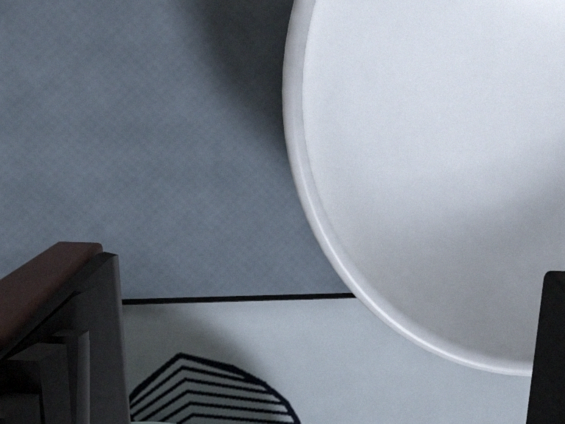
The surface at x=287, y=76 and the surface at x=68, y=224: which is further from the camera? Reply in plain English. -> The more distant is the surface at x=68, y=224.
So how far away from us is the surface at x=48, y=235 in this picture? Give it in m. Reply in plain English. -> The depth is 0.170 m.
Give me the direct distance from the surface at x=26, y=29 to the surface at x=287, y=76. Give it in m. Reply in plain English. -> ~0.079 m
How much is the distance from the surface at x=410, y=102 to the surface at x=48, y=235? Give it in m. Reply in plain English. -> About 0.099 m.
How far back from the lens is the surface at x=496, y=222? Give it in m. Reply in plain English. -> 0.174 m.
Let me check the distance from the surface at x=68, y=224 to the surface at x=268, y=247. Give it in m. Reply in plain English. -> About 0.053 m.
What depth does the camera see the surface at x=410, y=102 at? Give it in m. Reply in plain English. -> Close to 0.169 m.
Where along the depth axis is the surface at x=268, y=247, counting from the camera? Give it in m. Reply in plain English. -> I'd say 0.181 m.
